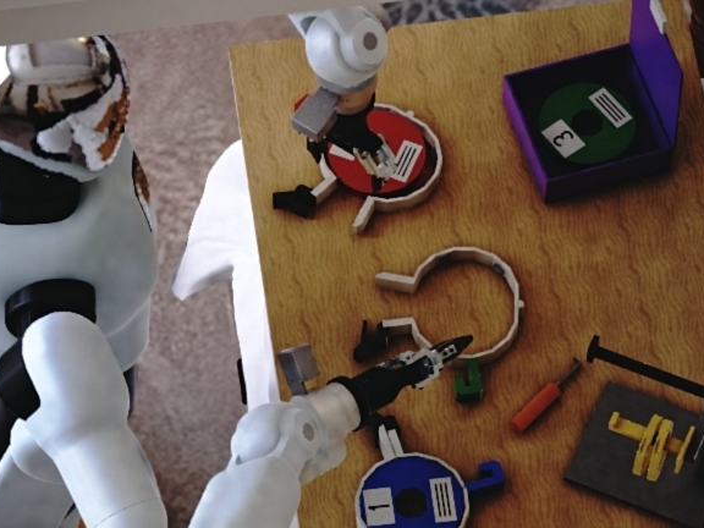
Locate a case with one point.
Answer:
(652, 59)

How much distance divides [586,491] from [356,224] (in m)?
0.468

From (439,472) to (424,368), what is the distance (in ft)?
0.561

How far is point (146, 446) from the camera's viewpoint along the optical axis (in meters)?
5.335

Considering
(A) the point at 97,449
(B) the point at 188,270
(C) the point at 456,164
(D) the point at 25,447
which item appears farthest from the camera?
(B) the point at 188,270

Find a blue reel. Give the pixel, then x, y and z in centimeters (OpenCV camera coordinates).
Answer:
(391, 478), at (4.9, 26.3, 452.4)

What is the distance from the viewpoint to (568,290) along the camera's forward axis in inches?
184.56

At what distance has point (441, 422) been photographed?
4.590m

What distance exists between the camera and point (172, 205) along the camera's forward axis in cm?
554.6

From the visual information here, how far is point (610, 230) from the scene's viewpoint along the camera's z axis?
473.4 cm

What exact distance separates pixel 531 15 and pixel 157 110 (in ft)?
2.983

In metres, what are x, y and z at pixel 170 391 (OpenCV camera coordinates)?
(-0.265, 0.186, 5.382)

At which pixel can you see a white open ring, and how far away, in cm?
[474, 375], 459.6 cm

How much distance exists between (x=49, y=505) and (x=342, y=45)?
730 millimetres

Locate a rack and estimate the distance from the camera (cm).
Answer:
(700,450), 455.8 cm

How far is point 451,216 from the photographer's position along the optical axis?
15.565 ft

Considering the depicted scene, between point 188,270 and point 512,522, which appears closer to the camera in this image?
point 512,522

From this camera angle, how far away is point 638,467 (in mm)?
4295

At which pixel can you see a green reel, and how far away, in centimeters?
[573, 104], 480.0 centimeters

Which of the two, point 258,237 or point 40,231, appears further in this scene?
point 258,237

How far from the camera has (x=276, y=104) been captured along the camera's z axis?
15.858 feet

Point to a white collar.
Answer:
(385, 204)

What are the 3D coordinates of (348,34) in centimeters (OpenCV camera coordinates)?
(-0.4, -27.3, 440.0)
